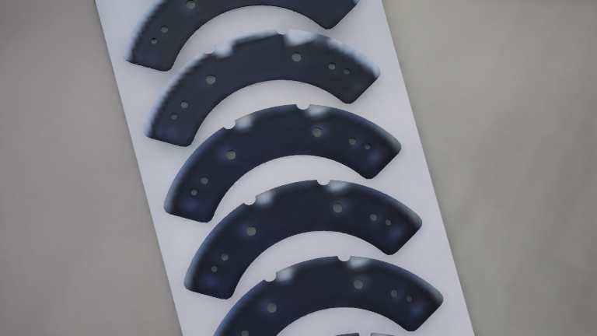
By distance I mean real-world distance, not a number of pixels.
From the point at (559,134), how far is the point at (413,39)?
~0.045 metres
How far is the point at (391,334) from me, looking through this camera?
~0.437 metres
How far into the scene is the point at (559,134), counting from the camera?
~0.447 metres
Tell me the distance from the viewpoint to the point at (209,173).
~0.437 metres
Please verify whether the lens is less than 0.77 metres from the point at (52,87). True or false?
true
I'd like the distance from the camera to the point at (413,39).
~0.447 metres
Depth reading at the point at (120,104)?
~0.441 metres
